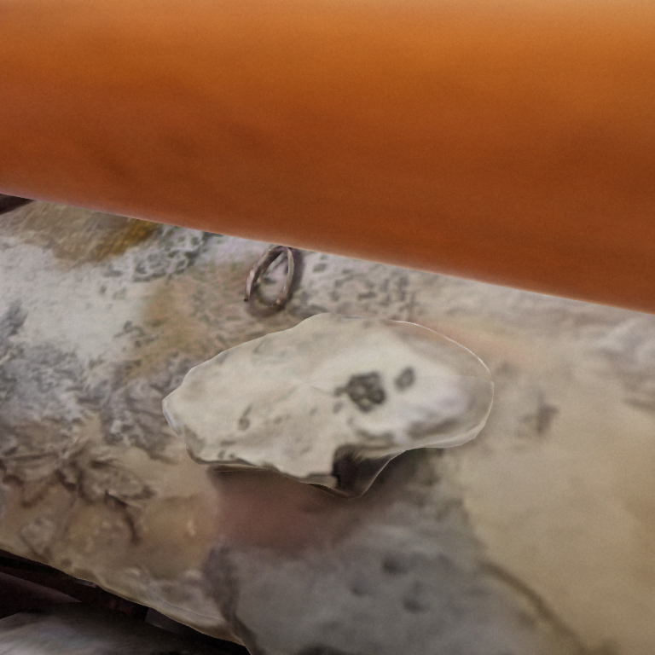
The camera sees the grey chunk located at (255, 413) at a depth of 0.30 m.
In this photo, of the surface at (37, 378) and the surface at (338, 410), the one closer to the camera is the surface at (338, 410).
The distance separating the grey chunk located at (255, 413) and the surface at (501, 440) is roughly 0.18 m.
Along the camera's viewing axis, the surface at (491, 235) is 0.10 m out.
